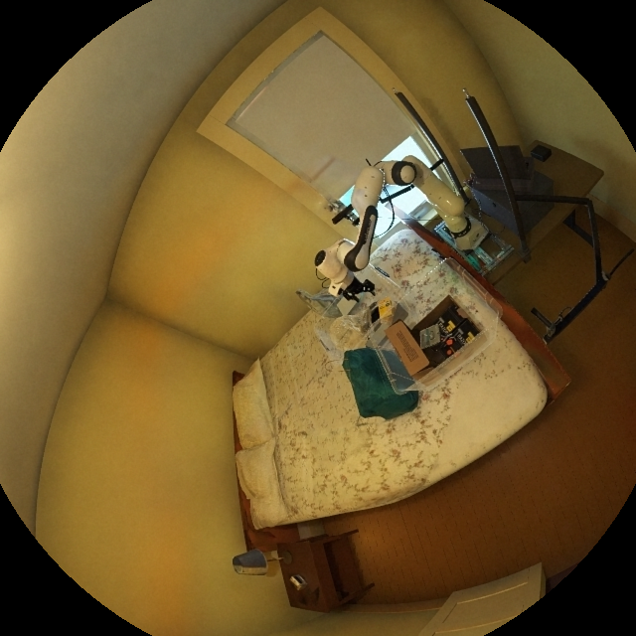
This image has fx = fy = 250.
[INFO] extra camera distance the pillow located at (254,421) compared to the point at (317,471) (metres): 0.44
[INFO] the point at (309,278) or the point at (246,342) nearer camera: point at (309,278)
[INFO] the point at (522,278) camera distance (metres): 1.49
